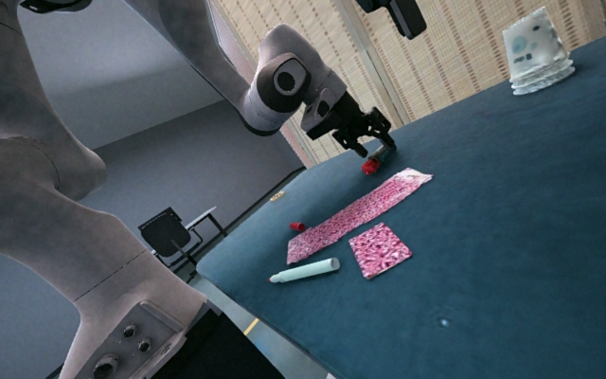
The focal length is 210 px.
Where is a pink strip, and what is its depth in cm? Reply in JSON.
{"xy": [336, 225], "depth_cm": 38.4}
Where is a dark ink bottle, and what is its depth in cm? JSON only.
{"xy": [380, 153], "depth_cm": 50.0}
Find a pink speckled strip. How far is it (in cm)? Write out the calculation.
Position in the image: (362, 207)
Edges: (352, 216), (385, 197)
Size in pixels = sqrt((385 - 352)^2 + (216 - 197)^2) = 38 px
True size: about 6.5 cm
Distance = focal length * true size / size in pixels = 210 * 6.5 / 38 = 35.9 cm
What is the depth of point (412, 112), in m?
0.847
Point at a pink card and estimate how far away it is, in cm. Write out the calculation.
Position in the image: (378, 250)
Edges: (357, 260), (398, 238)
Size in pixels = sqrt((398 - 357)^2 + (260 - 238)^2) = 47 px
True size: about 5.6 cm
Distance = focal length * true size / size in pixels = 210 * 5.6 / 47 = 25.0 cm
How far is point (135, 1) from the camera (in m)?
0.311
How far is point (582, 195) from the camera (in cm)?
17.4
